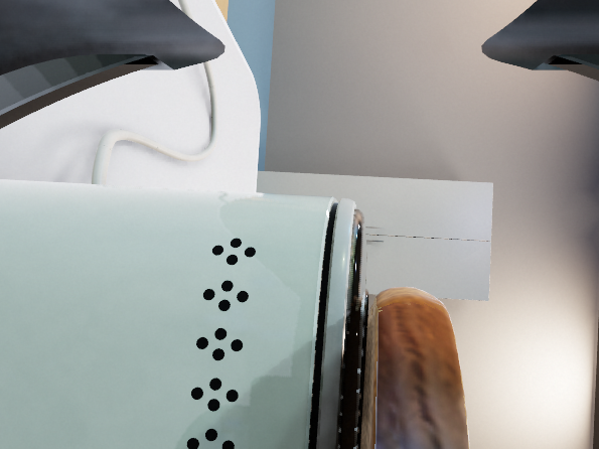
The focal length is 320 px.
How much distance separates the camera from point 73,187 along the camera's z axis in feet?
0.484

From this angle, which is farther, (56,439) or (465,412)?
(56,439)

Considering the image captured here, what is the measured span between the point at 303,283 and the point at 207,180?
32.3 cm

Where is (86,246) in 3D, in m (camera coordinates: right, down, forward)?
(-0.067, 0.011, 0.120)

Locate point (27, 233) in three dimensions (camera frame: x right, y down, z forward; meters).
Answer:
(-0.087, 0.007, 0.127)

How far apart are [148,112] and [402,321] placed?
0.295 m

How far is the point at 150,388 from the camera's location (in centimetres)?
9.9

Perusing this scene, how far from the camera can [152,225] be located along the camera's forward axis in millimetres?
122

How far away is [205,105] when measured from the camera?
40.3 cm

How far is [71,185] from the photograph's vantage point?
151 mm

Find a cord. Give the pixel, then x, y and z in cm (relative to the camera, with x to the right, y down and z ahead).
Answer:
[103, 147], at (-11.4, -4.0, 23.6)

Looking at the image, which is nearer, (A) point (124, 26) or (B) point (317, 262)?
(A) point (124, 26)

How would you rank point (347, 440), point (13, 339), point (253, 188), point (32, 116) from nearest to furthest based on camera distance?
point (347, 440) → point (13, 339) → point (32, 116) → point (253, 188)

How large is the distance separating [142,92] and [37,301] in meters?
0.226

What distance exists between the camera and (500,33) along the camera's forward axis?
0.014 metres

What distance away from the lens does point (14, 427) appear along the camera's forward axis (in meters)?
0.105

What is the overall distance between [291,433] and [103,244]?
0.287ft

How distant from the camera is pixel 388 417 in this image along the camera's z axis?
5.6 centimetres
